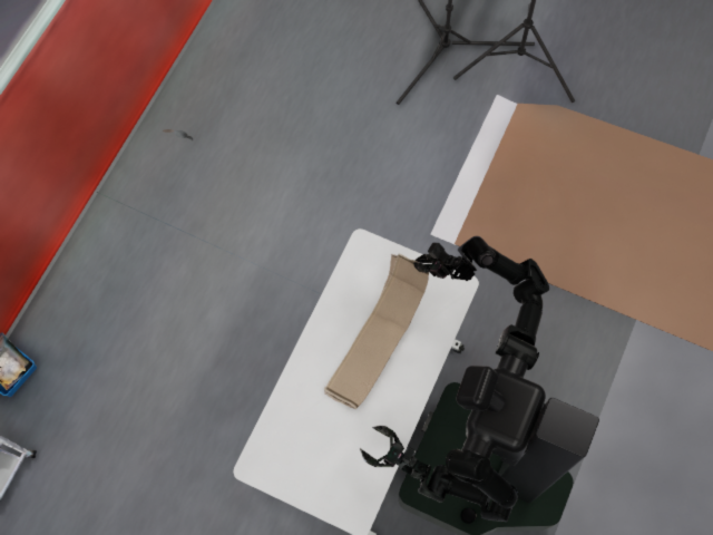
Question: depth from camera for the tripod at 449,6
[A] 4.1 ft
[B] 16.8 ft
[C] 8.3 ft
Answer: [B]

Question: Checking: how far is the long brown strip at 392,308 from my camera right now?
[A] 6.5 ft
[B] 13.2 ft
[C] 3.2 ft
[D] 1.6 ft
Answer: [B]

Question: If I'm looking through this camera, how far away is pixel 158,440?
[A] 15.4 ft
[B] 31.5 ft
Answer: [A]

Question: Of pixel 462,269 and pixel 626,225, is the latter farther from the camera?
[A] Yes
[B] No
Answer: [A]

Question: I need to know which of pixel 326,292 and pixel 99,409 is farther from the camera.
[A] pixel 99,409
[B] pixel 326,292
Answer: [A]

Question: distance from camera to pixel 319,323?
[A] 23.3 ft
[B] 40.8 ft
[C] 71.5 ft
[D] 13.3 ft
Answer: [D]

Question: dist the tripod at 449,6 to the long brown strip at 392,308?
[A] 4.3 ft
[B] 2.9 ft
[C] 1.9 ft
[D] 6.4 ft
Answer: [D]

Question: distance from camera to pixel 182,529?
[A] 14.9 ft
[B] 45.1 ft
[C] 25.9 ft
Answer: [A]

